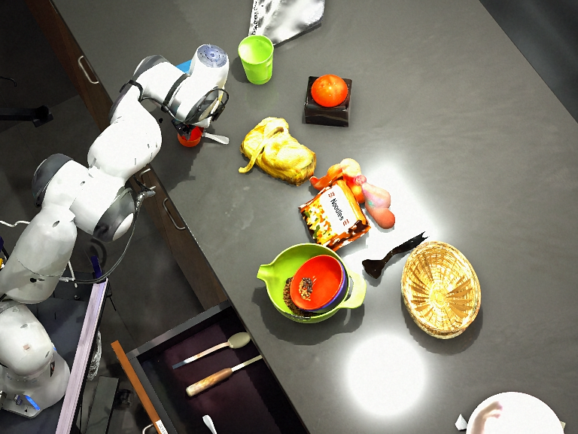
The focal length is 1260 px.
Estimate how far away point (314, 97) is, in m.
3.075
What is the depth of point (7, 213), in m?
4.123
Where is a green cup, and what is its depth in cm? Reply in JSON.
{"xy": [248, 48], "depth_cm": 318.2}
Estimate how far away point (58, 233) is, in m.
2.470
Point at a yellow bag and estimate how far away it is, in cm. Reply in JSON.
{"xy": [293, 169], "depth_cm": 301.9}
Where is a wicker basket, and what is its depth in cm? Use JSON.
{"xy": [437, 301], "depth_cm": 290.3}
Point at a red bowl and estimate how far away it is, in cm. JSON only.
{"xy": [323, 291], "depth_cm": 290.0}
